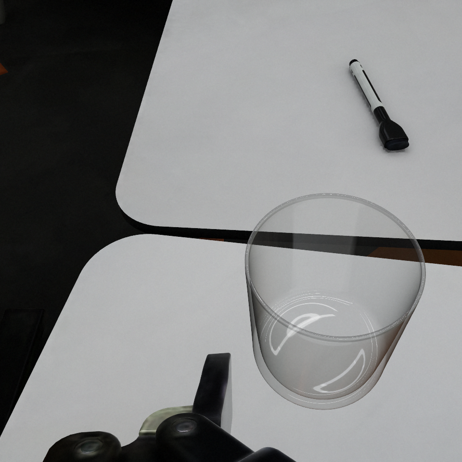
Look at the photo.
Gripper-view vertical move to point x=198, y=51: up
distance, fingertips to the clear cup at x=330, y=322: 5.3 inches
fingertip move to point x=417, y=45: 5.0 inches to the right / 6.6 inches up / 14.7 inches forward
point x=198, y=51 left or right of hand: left
